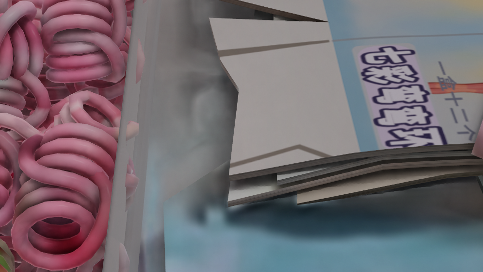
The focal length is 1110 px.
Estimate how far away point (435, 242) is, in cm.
55.2
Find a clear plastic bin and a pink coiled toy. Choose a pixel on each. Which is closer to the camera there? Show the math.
Clear plastic bin: at (123, 245), depth ~ 38.6 cm
Pink coiled toy: at (22, 14), depth ~ 51.6 cm
Compare the depths: 38.6 < 51.6
Answer: clear plastic bin
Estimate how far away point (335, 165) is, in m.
0.567
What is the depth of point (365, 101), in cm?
59.7
